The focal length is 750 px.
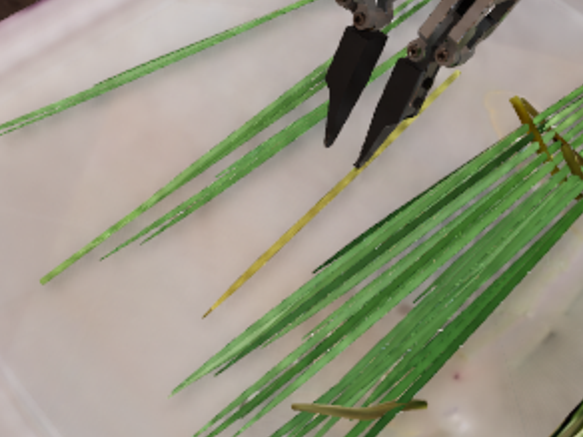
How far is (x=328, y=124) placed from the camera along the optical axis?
36.9 cm

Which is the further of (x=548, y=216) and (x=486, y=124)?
(x=486, y=124)

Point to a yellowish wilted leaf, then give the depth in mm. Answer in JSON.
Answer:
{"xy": [434, 94], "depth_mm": 434}

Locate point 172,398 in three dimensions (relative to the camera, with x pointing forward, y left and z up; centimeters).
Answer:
(33.8, 5.4, -8.2)

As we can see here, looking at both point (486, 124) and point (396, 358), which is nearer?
point (396, 358)

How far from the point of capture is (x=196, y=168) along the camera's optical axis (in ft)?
1.32

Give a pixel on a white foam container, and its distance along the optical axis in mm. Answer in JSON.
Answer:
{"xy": [14, 384], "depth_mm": 340}

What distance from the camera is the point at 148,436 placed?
1.076ft

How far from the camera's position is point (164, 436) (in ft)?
1.08

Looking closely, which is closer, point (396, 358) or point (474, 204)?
point (396, 358)

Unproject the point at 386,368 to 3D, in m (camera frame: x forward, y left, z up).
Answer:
(0.342, -0.044, -0.069)

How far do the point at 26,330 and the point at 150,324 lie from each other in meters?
0.06

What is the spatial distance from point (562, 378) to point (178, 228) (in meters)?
0.20

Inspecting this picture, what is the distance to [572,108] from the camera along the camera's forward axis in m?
0.43

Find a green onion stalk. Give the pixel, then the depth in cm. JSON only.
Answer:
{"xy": [304, 90], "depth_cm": 43.5}

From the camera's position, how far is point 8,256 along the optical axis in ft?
1.24

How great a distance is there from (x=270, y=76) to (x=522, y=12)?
0.16 m

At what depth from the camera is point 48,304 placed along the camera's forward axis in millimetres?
364

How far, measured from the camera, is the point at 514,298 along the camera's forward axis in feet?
1.20

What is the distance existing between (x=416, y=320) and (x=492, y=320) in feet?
0.12
